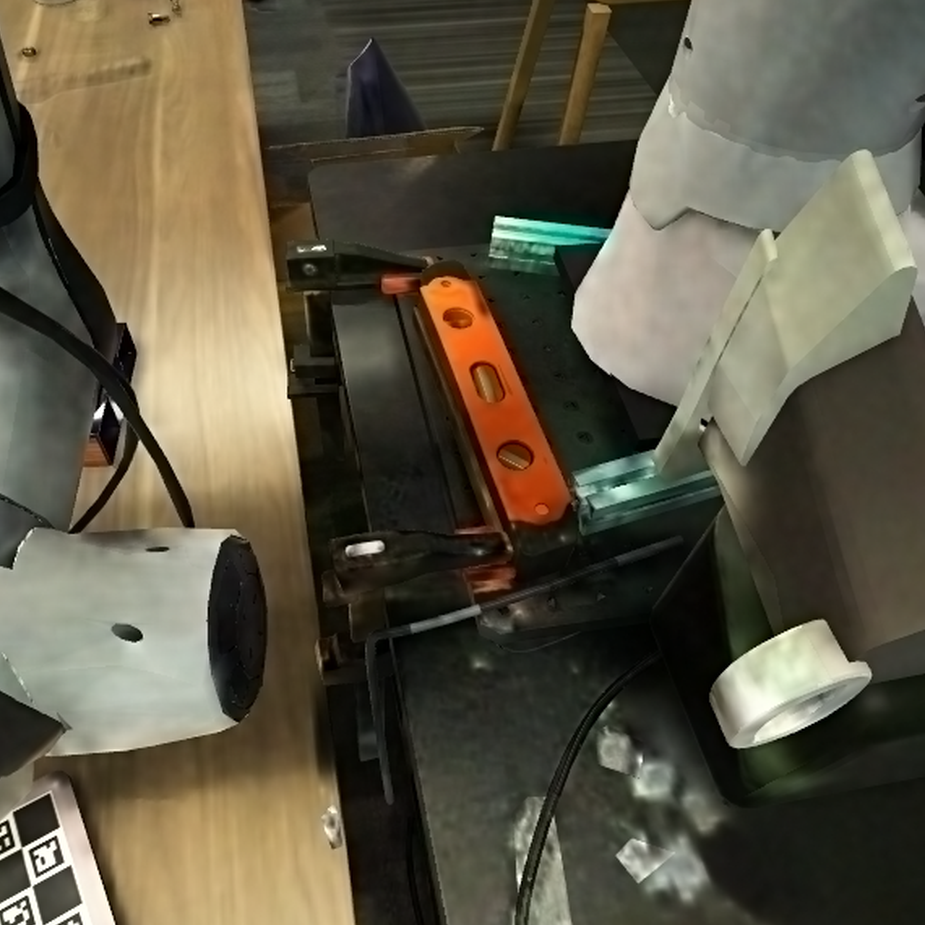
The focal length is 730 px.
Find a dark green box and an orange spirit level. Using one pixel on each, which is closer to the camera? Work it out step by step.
Dark green box: pixel (888, 593), depth ~ 19.3 cm
Orange spirit level: pixel (464, 354), depth ~ 42.8 cm
Depths: 19.3 < 42.8
Closer to the camera: dark green box
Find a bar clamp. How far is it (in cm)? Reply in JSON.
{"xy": [425, 550], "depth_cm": 34.9}
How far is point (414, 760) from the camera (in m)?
0.335
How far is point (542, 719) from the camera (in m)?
0.345
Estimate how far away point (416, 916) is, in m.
0.983
